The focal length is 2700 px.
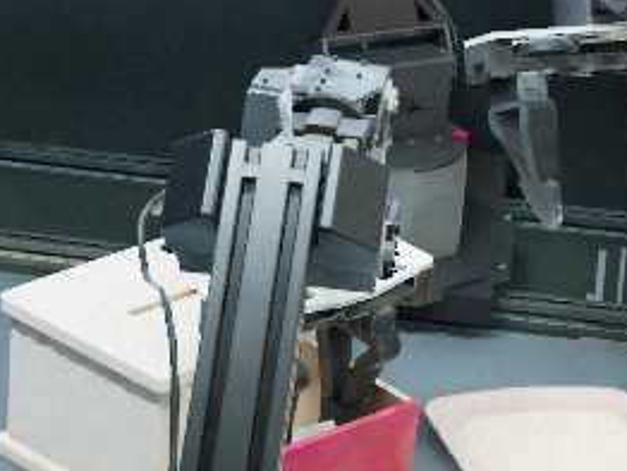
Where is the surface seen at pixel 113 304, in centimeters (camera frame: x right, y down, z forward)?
(-12.1, 4.2, 164.0)

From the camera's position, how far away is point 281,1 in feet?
6.852

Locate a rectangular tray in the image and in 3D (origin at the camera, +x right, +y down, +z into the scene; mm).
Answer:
[530,460], at (137, 143, 1727)

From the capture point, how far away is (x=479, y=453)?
1.730 meters

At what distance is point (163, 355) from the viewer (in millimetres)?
1583

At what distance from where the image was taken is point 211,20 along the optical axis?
2090 mm

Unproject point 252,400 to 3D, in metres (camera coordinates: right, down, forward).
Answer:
(-0.025, 0.068, 1.112)

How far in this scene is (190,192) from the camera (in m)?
1.153

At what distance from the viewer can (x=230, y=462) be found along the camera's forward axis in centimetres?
110.2

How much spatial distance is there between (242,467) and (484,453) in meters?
0.645

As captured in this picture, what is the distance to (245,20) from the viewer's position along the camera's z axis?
209.3cm

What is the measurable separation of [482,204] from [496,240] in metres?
0.064

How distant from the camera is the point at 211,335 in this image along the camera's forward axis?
1.122 metres
